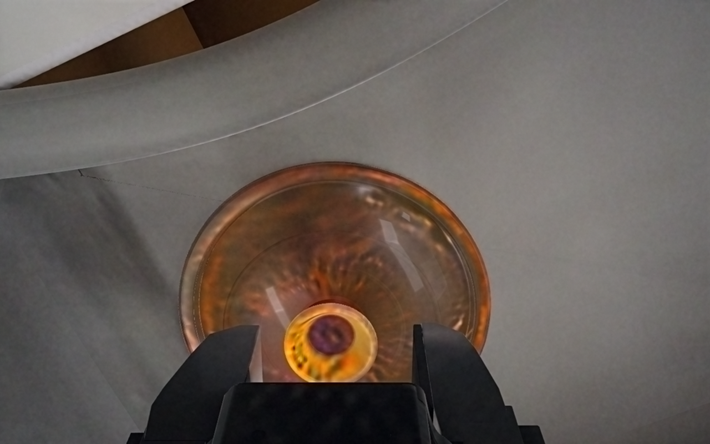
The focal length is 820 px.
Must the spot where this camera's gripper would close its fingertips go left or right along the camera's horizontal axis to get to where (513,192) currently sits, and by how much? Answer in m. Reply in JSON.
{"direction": "right", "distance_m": 0.044}

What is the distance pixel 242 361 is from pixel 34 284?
7.7 centimetres

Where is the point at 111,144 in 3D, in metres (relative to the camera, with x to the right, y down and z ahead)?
(-0.039, -0.012, 0.131)

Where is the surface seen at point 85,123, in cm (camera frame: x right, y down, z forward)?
(-4.2, -1.5, 12.9)

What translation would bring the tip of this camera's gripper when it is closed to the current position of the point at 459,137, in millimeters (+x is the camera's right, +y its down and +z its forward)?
(30, -54, 17)

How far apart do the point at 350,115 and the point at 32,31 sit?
87mm

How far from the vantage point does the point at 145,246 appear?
0.705ft

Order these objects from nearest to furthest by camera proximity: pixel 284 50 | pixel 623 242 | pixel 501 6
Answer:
pixel 284 50 → pixel 501 6 → pixel 623 242

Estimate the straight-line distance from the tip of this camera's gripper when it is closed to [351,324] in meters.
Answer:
0.021

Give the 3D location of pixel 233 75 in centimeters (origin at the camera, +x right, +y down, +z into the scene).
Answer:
(-1.9, -2.3, 12.7)

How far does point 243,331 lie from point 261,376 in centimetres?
1.3

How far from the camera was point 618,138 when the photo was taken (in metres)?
0.204

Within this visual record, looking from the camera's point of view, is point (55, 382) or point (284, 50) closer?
point (284, 50)

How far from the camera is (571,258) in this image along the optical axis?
216 millimetres

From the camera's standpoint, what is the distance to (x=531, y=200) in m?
0.210

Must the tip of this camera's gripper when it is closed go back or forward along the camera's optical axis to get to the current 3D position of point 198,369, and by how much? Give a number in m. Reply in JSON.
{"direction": "back", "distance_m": 0.025}

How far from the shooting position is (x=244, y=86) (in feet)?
0.416

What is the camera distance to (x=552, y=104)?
0.201 m

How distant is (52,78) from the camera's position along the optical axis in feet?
1.028

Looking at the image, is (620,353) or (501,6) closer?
(501,6)

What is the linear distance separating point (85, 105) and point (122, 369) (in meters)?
0.116

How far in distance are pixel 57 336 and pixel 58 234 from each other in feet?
0.088

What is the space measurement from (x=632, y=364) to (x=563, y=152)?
66 mm

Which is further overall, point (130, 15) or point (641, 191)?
point (641, 191)

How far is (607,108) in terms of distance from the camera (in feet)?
0.659

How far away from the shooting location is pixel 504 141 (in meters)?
0.204

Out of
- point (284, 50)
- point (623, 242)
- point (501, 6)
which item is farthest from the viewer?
point (623, 242)
